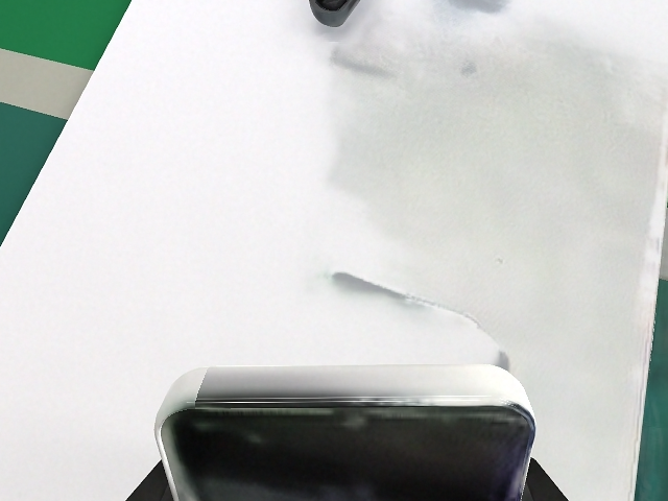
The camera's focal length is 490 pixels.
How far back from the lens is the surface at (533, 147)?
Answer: Approximately 25.9 cm.
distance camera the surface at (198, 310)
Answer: Approximately 24.2 cm.
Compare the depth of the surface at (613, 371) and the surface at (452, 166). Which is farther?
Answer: The surface at (452, 166).
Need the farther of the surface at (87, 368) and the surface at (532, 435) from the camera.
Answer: The surface at (87, 368).
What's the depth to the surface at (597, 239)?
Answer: Approximately 24.2 cm.
